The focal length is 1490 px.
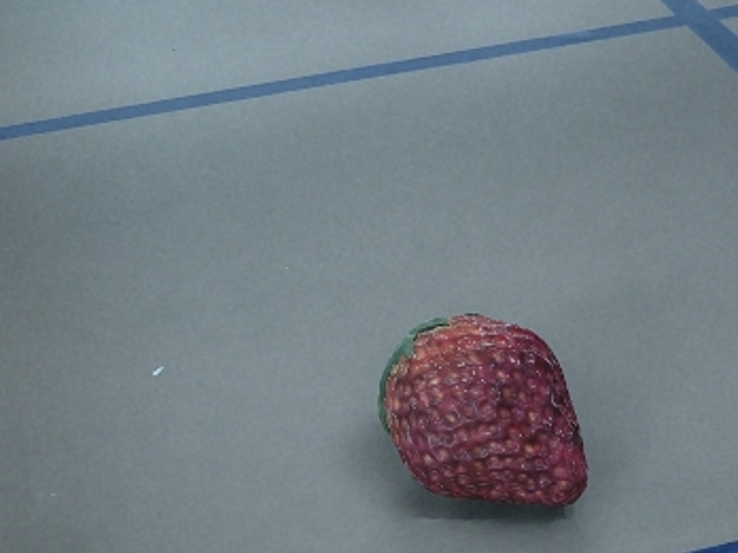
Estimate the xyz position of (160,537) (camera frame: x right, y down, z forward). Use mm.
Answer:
(-37, 46, 265)

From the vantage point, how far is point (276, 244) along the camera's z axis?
35.9 centimetres

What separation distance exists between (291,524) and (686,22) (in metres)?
0.25

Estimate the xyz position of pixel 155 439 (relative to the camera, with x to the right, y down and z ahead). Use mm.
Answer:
(-42, 32, 292)

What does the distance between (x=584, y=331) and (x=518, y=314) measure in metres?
0.02

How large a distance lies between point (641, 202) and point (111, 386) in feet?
0.43

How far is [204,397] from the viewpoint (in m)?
0.30

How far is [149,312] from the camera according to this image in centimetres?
33.7

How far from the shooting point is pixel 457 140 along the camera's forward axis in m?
0.40

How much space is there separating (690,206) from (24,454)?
0.531ft

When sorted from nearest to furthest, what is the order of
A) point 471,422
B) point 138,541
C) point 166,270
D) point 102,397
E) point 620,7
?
point 471,422 → point 138,541 → point 102,397 → point 166,270 → point 620,7

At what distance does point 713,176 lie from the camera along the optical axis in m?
0.36

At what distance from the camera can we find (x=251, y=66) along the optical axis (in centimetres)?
46.6

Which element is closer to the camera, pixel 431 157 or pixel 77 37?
pixel 431 157

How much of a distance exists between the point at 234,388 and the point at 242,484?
1.31 inches

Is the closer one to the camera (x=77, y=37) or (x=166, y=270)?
(x=166, y=270)

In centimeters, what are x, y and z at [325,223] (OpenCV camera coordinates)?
(-1.1, -1.3, 36.5)

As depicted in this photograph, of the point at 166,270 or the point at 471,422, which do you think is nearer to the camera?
the point at 471,422

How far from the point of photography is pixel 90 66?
0.48 meters

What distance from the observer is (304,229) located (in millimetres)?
364

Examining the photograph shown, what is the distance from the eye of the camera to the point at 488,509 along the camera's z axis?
0.852 ft

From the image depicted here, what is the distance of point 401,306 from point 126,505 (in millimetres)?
81

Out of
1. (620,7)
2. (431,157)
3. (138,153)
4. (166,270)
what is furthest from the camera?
(620,7)
